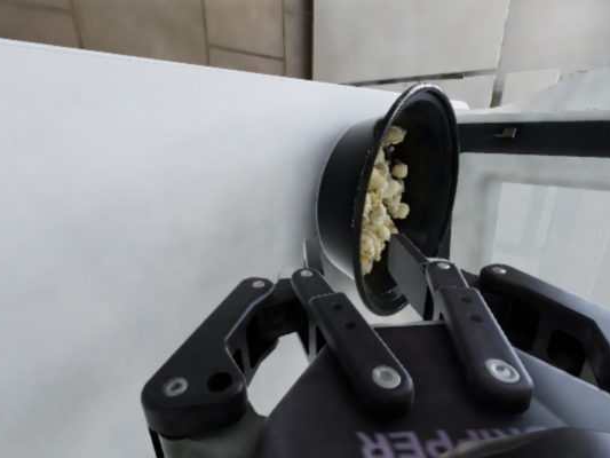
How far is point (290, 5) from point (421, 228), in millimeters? 1120 mm
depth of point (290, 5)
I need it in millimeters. 1100 mm
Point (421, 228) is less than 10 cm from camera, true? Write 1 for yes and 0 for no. 0
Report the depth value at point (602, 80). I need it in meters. 0.269 m
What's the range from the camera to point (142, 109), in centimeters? 13.7 cm
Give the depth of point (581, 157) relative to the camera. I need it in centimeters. 28.2 cm
